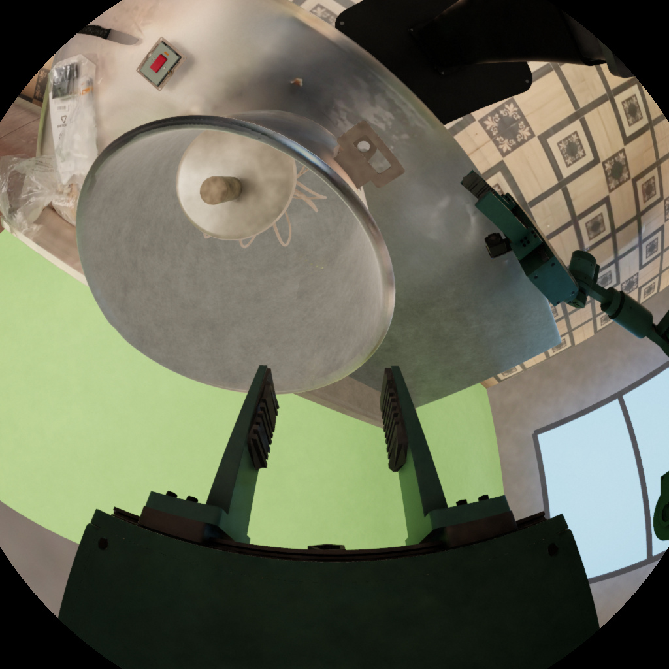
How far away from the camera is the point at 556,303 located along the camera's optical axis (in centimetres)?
27.8

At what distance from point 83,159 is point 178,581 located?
30.68 inches

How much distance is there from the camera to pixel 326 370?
0.342m

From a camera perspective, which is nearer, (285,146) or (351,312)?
(285,146)

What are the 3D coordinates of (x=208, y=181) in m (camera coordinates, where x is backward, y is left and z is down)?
(-0.176, 0.100, -0.121)

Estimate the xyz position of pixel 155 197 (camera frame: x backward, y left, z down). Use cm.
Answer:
(-30.3, 25.9, -19.9)

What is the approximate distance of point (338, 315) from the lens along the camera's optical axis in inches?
14.85

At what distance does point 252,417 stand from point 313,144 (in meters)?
0.210

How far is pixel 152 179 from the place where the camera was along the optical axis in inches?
10.45

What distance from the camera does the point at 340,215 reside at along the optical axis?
46.1 cm

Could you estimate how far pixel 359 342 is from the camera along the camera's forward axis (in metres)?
0.302

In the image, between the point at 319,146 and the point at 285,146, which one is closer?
the point at 285,146

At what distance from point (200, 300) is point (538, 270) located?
49.1cm

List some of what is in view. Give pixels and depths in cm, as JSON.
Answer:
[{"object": "plastic parts bag", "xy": [85, 157], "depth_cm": 34.2}, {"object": "wire whisk", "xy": [255, 198], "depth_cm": 22.8}]

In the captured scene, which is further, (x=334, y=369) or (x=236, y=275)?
(x=236, y=275)

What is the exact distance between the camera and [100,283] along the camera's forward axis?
0.807 ft

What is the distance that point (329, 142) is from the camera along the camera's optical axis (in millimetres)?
243

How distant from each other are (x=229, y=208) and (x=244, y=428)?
0.712ft
